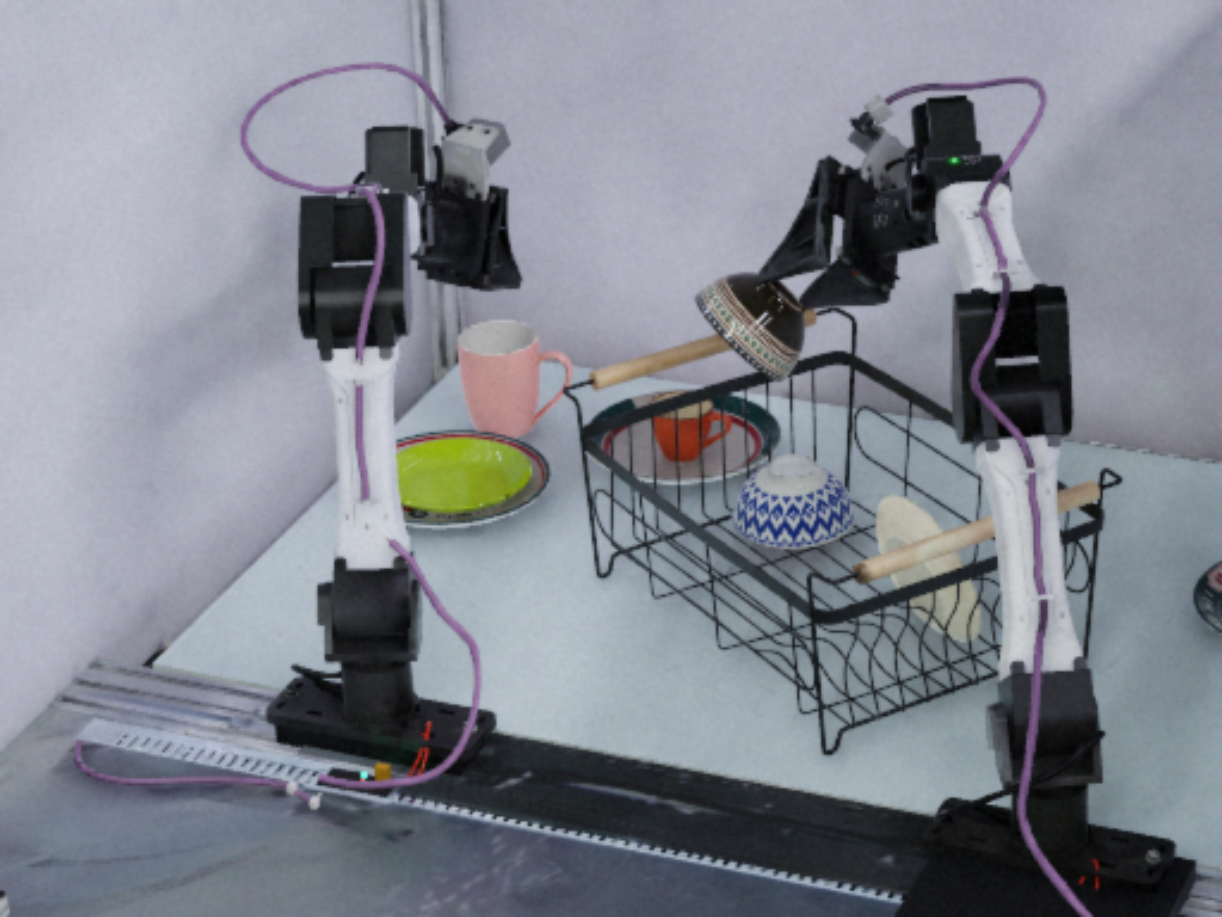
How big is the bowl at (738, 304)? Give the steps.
Physical span ~ 10.4 cm
Edge pixels: (718, 277), (799, 357)
Span in pixels = sqrt((799 - 718)**2 + (357 - 277)**2) = 114 px
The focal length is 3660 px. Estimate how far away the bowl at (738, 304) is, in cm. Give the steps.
Distance from the camera = focal length * physical span / span in pixels = 3660 * 10.4 / 114 = 333.9 cm
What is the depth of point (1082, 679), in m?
2.938
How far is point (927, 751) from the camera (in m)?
3.177
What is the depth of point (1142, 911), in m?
2.913
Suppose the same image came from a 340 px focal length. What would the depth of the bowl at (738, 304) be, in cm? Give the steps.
Distance from the camera = focal length * physical span / span in pixels = 340 * 10.4 / 114 = 31.0 cm
